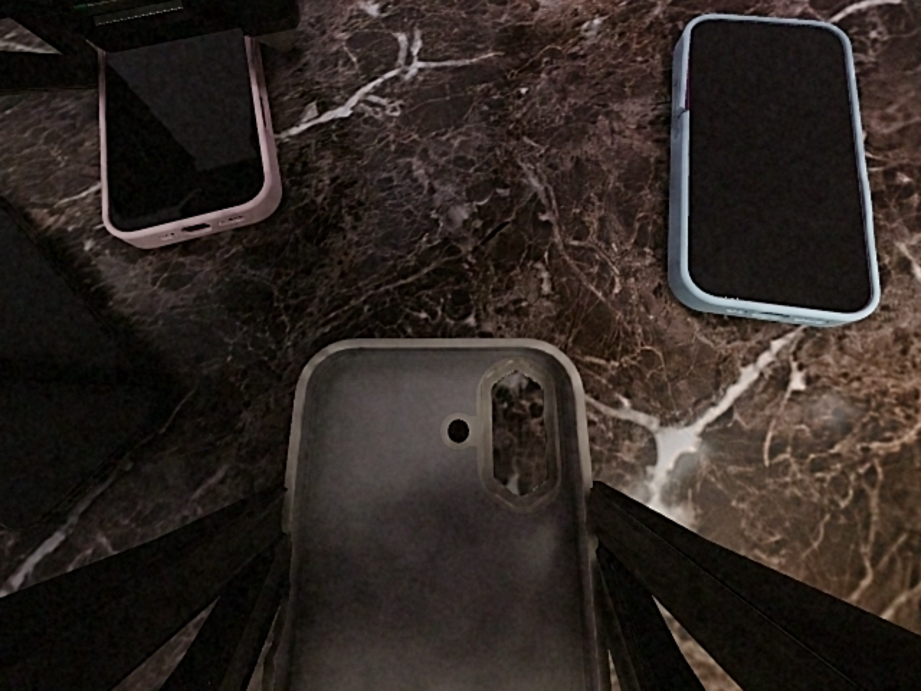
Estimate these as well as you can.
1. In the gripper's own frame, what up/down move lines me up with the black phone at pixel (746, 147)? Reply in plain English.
The TCP, moving up or down in the gripper frame to center on the black phone at pixel (746, 147), needs to go 10.7 centimeters up.
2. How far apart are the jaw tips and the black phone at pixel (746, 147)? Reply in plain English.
The black phone at pixel (746, 147) is 19.4 centimeters away.
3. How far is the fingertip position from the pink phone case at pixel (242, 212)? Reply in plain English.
About 14.6 centimeters from the pink phone case at pixel (242, 212).
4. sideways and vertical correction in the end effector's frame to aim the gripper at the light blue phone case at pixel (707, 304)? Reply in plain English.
Aligning the claw with the light blue phone case at pixel (707, 304) in gripper coordinates takes 10.5 centimeters right and 4.3 centimeters up.
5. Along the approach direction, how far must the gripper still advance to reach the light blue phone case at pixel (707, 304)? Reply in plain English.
6.2 centimeters more.
